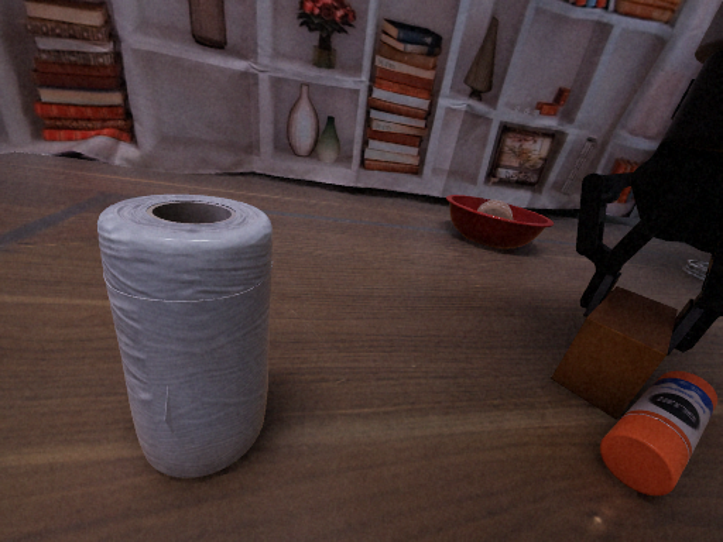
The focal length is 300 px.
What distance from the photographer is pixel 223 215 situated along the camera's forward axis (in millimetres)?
106

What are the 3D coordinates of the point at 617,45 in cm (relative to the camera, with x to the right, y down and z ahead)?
(53.4, -46.9, 63.1)

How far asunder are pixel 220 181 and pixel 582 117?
2.606 ft

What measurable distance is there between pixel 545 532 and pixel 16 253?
0.382 meters

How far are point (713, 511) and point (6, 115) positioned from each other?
0.882 metres

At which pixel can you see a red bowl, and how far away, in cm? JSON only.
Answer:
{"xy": [463, 215], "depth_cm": 45.9}

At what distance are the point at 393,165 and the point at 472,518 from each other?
0.632 meters

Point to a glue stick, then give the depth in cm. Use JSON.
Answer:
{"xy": [672, 402], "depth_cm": 16.7}

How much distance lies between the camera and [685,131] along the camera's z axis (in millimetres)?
171

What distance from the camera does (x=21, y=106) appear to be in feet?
1.589

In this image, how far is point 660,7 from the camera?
1.981 ft

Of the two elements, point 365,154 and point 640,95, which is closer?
point 365,154

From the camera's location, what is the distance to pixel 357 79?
0.571 metres

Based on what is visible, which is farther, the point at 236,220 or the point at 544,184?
the point at 544,184

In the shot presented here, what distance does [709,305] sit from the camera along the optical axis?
0.608 feet

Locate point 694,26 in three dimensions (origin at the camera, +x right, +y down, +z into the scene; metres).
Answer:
(0.722, -0.532, 0.658)

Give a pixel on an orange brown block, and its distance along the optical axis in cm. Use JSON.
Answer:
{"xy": [637, 330], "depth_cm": 18.3}

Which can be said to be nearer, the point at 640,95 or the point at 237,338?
the point at 237,338

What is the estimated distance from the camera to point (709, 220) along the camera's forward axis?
0.591ft

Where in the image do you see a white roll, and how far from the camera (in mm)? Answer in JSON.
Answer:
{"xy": [156, 250], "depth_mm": 76}

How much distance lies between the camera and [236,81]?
548mm
